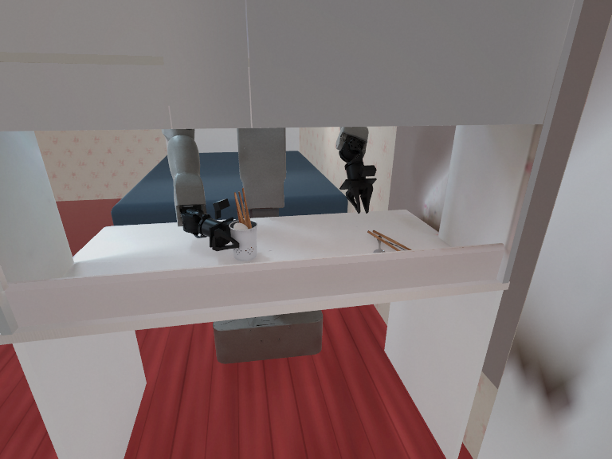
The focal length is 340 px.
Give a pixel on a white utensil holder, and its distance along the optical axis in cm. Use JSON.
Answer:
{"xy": [245, 243], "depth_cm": 96.8}

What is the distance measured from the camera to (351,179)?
3.409 ft

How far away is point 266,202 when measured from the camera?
4.568 feet

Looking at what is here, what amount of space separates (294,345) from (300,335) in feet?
0.190

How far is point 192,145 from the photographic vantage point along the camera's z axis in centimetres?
117.1

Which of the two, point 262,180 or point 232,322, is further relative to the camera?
point 232,322

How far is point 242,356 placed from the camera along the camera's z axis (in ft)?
5.042

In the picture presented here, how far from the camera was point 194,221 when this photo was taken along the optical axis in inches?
41.54

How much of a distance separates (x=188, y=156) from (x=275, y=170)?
34.5 centimetres

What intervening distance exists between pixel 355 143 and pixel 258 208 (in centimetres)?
51.3

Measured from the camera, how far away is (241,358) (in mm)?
1539

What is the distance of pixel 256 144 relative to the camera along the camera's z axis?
1.299 m

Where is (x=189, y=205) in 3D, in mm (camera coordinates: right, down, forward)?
(-372, -77, 1077)

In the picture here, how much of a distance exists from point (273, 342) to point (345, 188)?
829 millimetres

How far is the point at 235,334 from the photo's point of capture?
1.484 m

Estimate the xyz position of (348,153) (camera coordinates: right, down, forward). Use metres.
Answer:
(0.136, -0.243, 1.080)

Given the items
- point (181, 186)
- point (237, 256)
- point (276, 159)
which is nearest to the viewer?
point (237, 256)

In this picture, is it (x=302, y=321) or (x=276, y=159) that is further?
(x=302, y=321)
